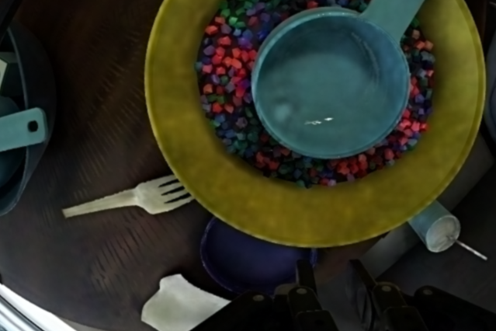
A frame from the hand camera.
- find the forward offset of the teal measuring cup at (x=348, y=70) from the fingertips along the approach axis
- ~1.3 cm
- Is the gripper lined up with point (x=182, y=203) to within 4.4 cm? (Y/N)
- N
- how much left or right till im lined up with the white fork
- left: 12.2 cm
